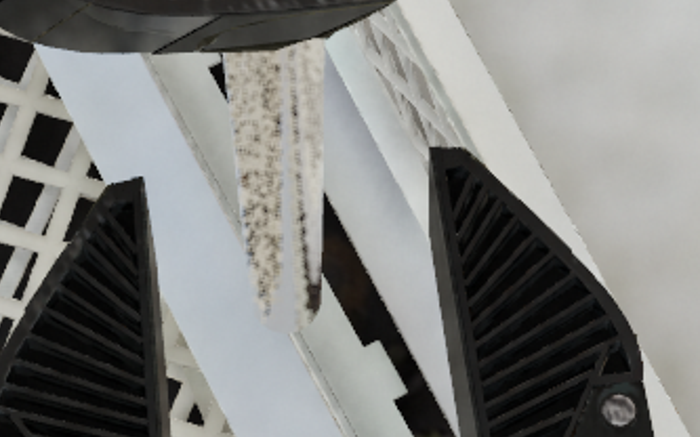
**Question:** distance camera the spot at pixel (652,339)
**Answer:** 539 mm.

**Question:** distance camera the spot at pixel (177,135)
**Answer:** 528 mm.

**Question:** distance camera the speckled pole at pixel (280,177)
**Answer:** 365 mm.

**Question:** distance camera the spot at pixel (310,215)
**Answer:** 394 mm.

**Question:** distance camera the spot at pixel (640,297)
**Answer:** 543 mm.

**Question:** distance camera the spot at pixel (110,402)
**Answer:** 301 mm.

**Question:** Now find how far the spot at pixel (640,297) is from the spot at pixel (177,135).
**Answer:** 123 mm.

